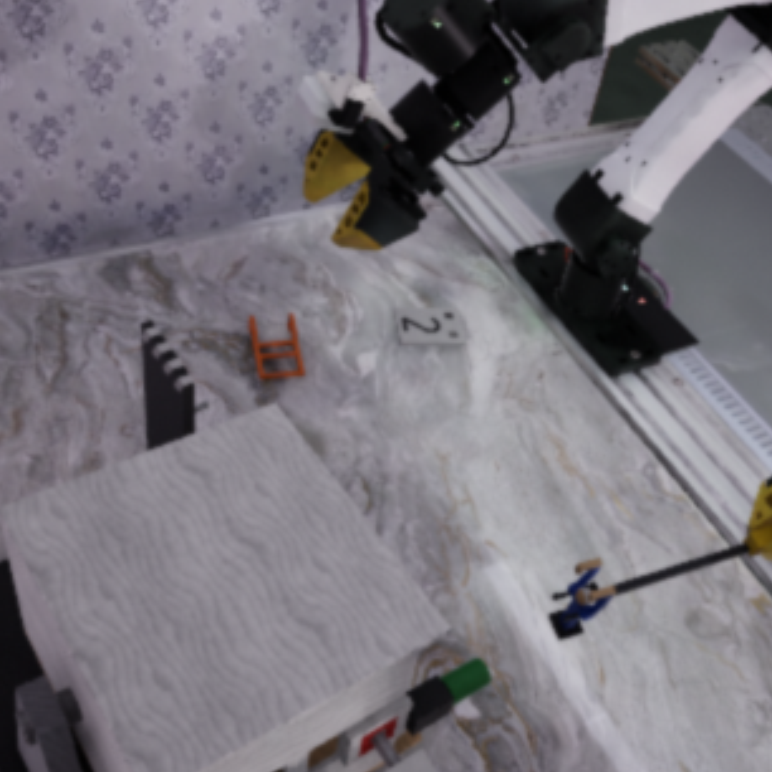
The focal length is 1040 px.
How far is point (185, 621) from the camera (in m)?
0.556
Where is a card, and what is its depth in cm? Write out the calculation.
Position in the image: (425, 331)
Edges: (396, 326), (461, 326)
Span in the image = 461 - 396 = 65 px
Physical span ≈ 6.7 cm
Depth = focal length * physical span / span in the image = 1040 * 6.7 / 65 = 107.2 cm
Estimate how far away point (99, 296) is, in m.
1.018
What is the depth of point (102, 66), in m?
1.010
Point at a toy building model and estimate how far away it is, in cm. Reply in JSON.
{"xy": [107, 684], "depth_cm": 52.3}
